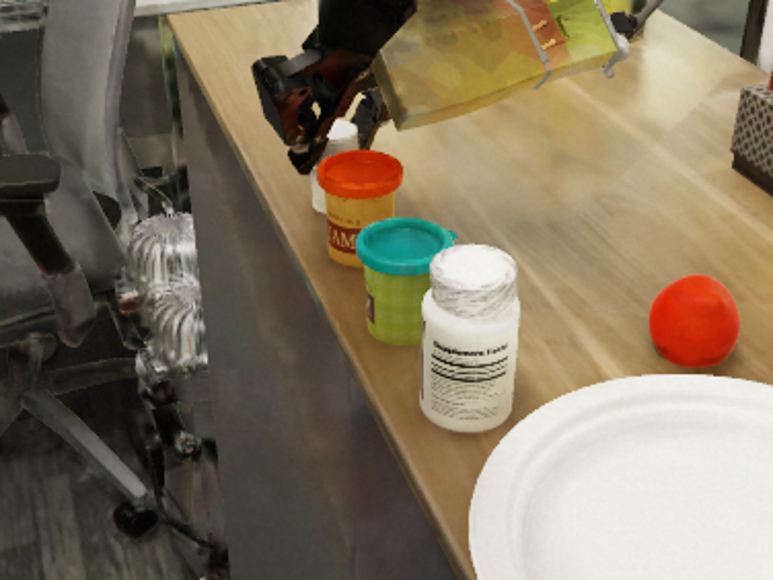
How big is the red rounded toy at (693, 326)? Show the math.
Physical size ~ 4.8 cm
Endpoints: (693, 275), (693, 368)
Size in the image = 368 - 275 = 93 px
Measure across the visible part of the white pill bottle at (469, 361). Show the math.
Physical size ~ 4.5 cm
Endpoints: (421, 358), (515, 365)
Size in the image = sqrt((515 - 421)**2 + (365 - 358)**2) = 94 px
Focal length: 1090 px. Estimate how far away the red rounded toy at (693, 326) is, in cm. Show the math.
Depth = focal length * physical size / size in the image = 1090 * 4.8 / 93 = 56.3 cm
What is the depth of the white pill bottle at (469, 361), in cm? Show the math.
Depth = focal length * physical size / size in the image = 1090 * 4.5 / 94 = 52.2 cm
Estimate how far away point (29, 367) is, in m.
1.98
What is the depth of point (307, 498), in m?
1.35
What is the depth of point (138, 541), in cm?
192.5
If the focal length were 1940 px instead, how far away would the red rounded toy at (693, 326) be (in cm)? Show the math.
Depth = focal length * physical size / size in the image = 1940 * 4.8 / 93 = 100.1 cm
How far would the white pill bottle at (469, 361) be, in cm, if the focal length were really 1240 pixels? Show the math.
Depth = focal length * physical size / size in the image = 1240 * 4.5 / 94 = 59.4 cm
